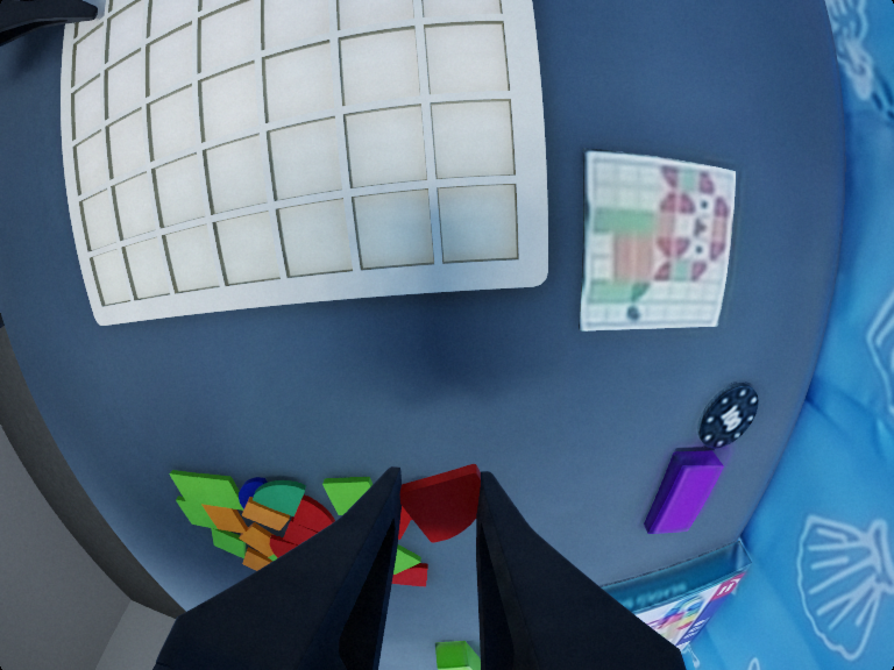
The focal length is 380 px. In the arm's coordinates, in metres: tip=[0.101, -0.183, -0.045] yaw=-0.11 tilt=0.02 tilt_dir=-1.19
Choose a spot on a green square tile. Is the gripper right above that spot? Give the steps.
Green square tile: at (222, 536)
Where the gripper would land: (445, 387)
Gap right in the picture ≈ -0.146 m
Gap up in the picture ≈ -0.132 m
Picture right, in the arm's axes = (cos(yaw), sin(yaw)) = (cos(-0.11), sin(-0.11)) = (0.994, -0.110)
Picture up, in the arm's axes = (-sin(yaw), cos(yaw)) = (0.110, 0.994)
Move = gap right · picture right + gap up · picture up = -0.146 · (0.994, -0.110) + (-0.132) · (0.110, 0.994) = (-0.160, -0.115) m
New position = tip + move = (0.101, -0.183) + (-0.160, -0.115) = (-0.059, -0.298) m
Length of the move = √((-0.160)² + (-0.115)²) = 0.197 m
Lined up (within 0.02 m)? 0.197 ≥ 0.02, so no
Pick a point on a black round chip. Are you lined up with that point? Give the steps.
Black round chip: at (725, 419)
Where the gripper would land: (445, 387)
Gap right in the picture ≈ 0.145 m
Gap up in the picture ≈ -0.015 m
Picture right, in the arm's axes = (cos(yaw), sin(yaw)) = (cos(-0.11), sin(-0.11)) = (0.994, -0.110)
Picture up, in the arm's axes = (-sin(yaw), cos(yaw)) = (0.110, 0.994)
Move = gap right · picture right + gap up · picture up = 0.145 · (0.994, -0.110) + (-0.015) · (0.110, 0.994) = (0.142, -0.031) m
New position = tip + move = (0.101, -0.183) + (0.142, -0.031) = (0.243, -0.214) m
Length of the move = √(0.142² + (-0.031)²) = 0.145 m
Lined up (within 0.02 m)? 0.145 ≥ 0.02, so no
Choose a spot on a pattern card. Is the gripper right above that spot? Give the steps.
Pattern card: at (645, 234)
Where the gripper would land: (445, 387)
Gap right in the picture ≈ 0.072 m
Gap up in the picture ≈ 0.068 m
Picture right, in the arm's axes = (cos(yaw), sin(yaw)) = (cos(-0.11), sin(-0.11)) = (0.994, -0.110)
Picture up, in the arm's axes = (-sin(yaw), cos(yaw)) = (0.110, 0.994)
Move = gap right · picture right + gap up · picture up = 0.072 · (0.994, -0.110) + 0.068 · (0.110, 0.994) = (0.079, 0.060) m
New position = tip + move = (0.101, -0.183) + (0.079, 0.060) = (0.180, -0.123) m
Length of the move = √(0.079² + 0.060²) = 0.099 m
Lined up (within 0.02 m)? 0.099 ≥ 0.02, so no
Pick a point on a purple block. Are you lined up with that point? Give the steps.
Purple block: at (680, 510)
Where the gripper would land: (445, 387)
Gap right in the picture ≈ 0.137 m
Gap up in the picture ≈ -0.074 m
Picture right, in the arm's axes = (cos(yaw), sin(yaw)) = (cos(-0.11), sin(-0.11)) = (0.994, -0.110)
Picture up, in the arm's axes = (-sin(yaw), cos(yaw)) = (0.110, 0.994)
Move = gap right · picture right + gap up · picture up = 0.137 · (0.994, -0.110) + (-0.074) · (0.110, 0.994) = (0.128, -0.089) m
New position = tip + move = (0.101, -0.183) + (0.128, -0.089) = (0.229, -0.272) m
Length of the move = √(0.128² + (-0.089)²) = 0.156 m
Lined up (within 0.02 m)? 0.156 ≥ 0.02, so no
